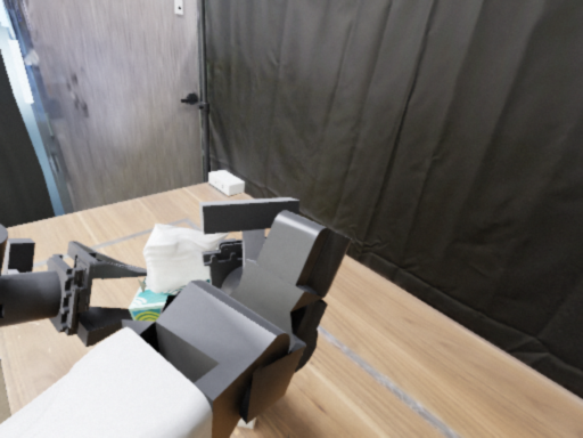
Between pixel (22,293) and the white power socket box near (238,187), the one lying at greater depth is the white power socket box near (238,187).
Looking through the camera, pixel (581,429) is about 0.51 meters away.
In this image, the depth of pixel (32,51) is roughly 1.52 meters.
The estimated depth of pixel (16,111) from the camera is 1.54 meters.
distance from pixel (22,293) to the white power socket box near (238,187) is roughly 0.82 meters
The picture puts pixel (19,154) at a depth of 1.62 meters.
